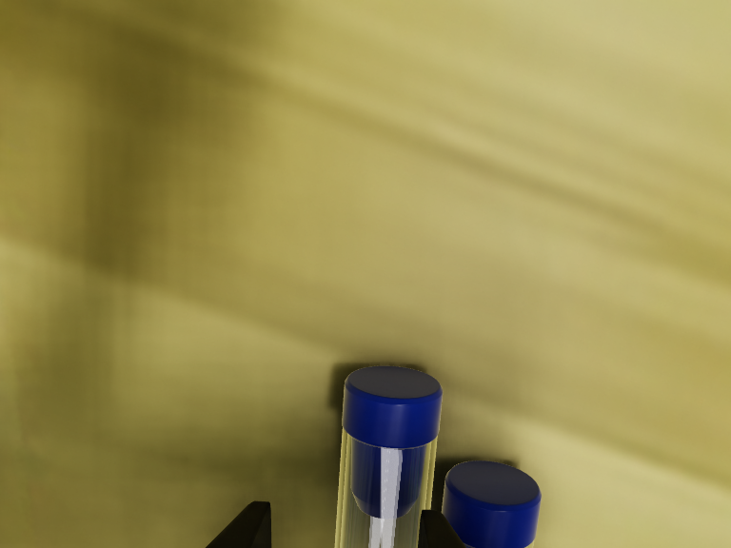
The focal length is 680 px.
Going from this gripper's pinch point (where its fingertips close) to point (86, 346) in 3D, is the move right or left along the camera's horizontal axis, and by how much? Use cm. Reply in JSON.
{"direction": "left", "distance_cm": 4.5}

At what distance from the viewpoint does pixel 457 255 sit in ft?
0.38

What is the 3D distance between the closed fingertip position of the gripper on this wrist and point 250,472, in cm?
2.2

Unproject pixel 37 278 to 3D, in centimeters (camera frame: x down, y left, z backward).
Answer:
(0.1, 5.6, -11.5)

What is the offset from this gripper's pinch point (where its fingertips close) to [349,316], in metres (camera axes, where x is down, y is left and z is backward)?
(-0.035, -0.001, -0.007)

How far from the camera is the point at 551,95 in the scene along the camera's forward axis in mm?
109

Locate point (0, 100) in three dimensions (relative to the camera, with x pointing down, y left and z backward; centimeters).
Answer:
(-2.8, 5.9, -11.0)

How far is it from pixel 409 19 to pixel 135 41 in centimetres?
4.4

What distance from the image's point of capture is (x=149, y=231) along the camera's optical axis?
0.11 meters

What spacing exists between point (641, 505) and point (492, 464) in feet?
0.10

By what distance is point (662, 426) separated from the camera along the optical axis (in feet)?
0.40

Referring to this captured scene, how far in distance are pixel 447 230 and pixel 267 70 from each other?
0.128 ft

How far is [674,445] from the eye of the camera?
0.12 metres

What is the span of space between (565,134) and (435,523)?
0.07 m

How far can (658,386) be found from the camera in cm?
11.9

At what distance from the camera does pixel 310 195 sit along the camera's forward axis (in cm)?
11.3

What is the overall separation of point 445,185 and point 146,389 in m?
0.06

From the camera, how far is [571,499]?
123 mm

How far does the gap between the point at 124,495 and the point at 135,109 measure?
68mm

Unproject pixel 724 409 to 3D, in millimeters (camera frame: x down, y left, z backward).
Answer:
(24, -64, -120)

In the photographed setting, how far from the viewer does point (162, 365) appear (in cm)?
11.8
